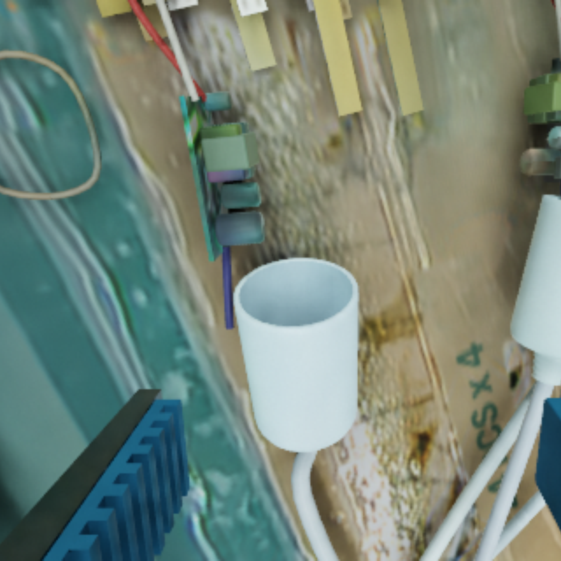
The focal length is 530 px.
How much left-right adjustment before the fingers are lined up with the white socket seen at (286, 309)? About 0.7 in to the left, I think.
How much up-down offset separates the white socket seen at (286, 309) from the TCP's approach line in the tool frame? About 0.1 in up.
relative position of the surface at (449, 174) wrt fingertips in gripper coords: 1.1 in to the right, 1.4 in up and 3.2 in forward to get there.
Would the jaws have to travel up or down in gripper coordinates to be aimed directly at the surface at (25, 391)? For pointing at the surface at (25, 391), the required vertical shift in gripper coordinates is down.
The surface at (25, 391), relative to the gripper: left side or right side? Hmm, left.
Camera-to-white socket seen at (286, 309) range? Somewhere near 5.4 in.
